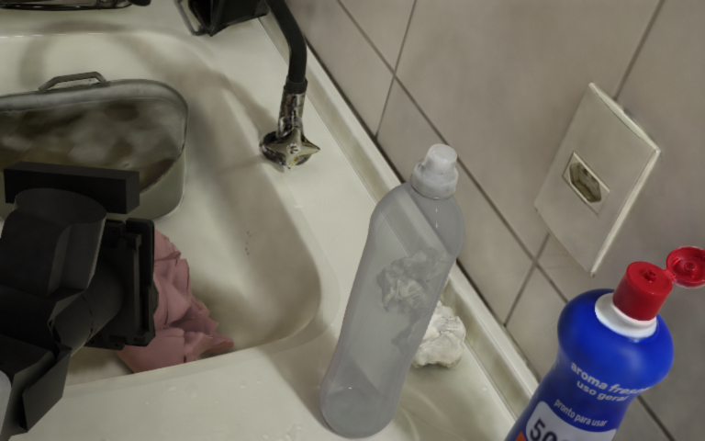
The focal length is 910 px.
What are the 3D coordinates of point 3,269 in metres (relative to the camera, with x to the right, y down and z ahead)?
(-0.214, 0.030, 0.558)

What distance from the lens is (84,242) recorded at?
0.576m

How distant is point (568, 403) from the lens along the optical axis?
550mm

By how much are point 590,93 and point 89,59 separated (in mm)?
628

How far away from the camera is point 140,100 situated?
3.356ft

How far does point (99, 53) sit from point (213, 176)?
0.673 feet

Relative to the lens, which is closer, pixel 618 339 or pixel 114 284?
pixel 618 339

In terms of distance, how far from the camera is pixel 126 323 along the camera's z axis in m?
0.694

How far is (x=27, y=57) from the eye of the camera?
1.007 meters

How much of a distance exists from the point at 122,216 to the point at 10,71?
0.232m

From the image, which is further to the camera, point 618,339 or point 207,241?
point 207,241

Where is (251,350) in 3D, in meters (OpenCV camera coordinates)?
(-0.082, 0.105, 0.733)

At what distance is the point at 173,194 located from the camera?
959 mm

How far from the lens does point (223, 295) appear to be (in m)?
0.895

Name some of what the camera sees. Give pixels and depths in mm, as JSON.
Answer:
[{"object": "black metal rack", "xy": [45, 6], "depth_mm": 1023}, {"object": "white wall socket", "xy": [598, 162], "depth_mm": 625}, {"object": "blue cleaner bottle", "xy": [599, 343], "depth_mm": 514}, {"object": "clear bottle", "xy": [381, 295], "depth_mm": 585}, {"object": "tap handle", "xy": [298, 143], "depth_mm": 874}]

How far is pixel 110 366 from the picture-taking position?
0.805 metres

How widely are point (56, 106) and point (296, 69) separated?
0.971ft

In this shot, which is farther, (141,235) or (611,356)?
(141,235)
